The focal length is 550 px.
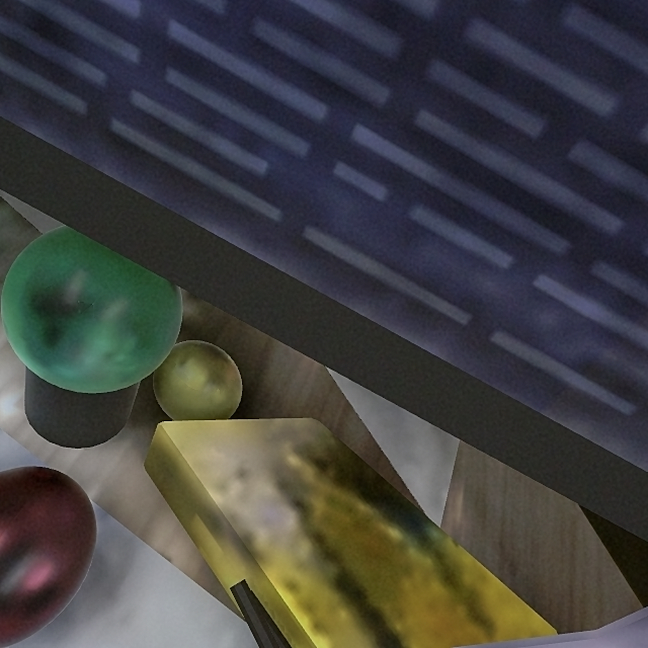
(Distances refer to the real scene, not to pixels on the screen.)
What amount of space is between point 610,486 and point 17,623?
16.4cm

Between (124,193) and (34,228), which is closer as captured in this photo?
(124,193)

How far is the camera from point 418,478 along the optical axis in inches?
11.08

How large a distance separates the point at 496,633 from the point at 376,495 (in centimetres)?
6.5

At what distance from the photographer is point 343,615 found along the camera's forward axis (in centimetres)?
18.7

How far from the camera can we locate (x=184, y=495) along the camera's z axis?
0.212m

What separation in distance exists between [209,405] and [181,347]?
0.028 meters

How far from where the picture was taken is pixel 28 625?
0.163 m

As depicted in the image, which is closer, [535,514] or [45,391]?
[45,391]

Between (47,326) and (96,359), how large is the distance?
17mm

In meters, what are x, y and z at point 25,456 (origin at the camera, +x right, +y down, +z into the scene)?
(-0.118, 0.052, 0.217)

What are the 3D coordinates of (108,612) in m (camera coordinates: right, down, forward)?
(-0.077, 0.102, 0.196)

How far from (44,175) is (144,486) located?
15.4cm

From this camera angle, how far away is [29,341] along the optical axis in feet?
0.554

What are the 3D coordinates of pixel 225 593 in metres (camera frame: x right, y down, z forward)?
(-0.039, 0.106, 0.216)

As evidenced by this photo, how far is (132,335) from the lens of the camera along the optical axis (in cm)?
17.3

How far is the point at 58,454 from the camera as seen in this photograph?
0.735 ft

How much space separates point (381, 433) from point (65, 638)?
164 mm

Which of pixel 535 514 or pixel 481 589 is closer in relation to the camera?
pixel 481 589

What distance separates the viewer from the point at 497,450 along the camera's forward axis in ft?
0.385

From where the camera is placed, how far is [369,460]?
0.280 metres

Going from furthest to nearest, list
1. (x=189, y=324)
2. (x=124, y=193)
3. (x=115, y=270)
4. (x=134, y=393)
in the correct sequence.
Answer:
(x=189, y=324) > (x=134, y=393) > (x=115, y=270) > (x=124, y=193)

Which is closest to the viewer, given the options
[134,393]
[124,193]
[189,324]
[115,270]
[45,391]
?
[124,193]
